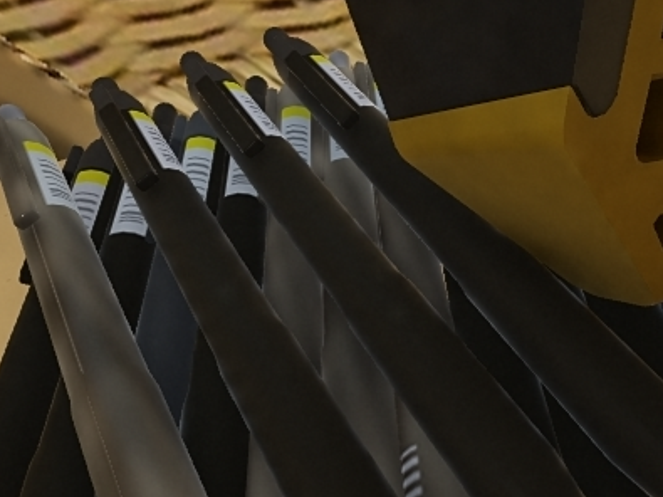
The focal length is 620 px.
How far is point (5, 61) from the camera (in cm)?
14.6
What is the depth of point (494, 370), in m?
0.087
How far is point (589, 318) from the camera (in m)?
0.080
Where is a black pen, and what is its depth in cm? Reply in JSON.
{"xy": [314, 449], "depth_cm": 7.1}
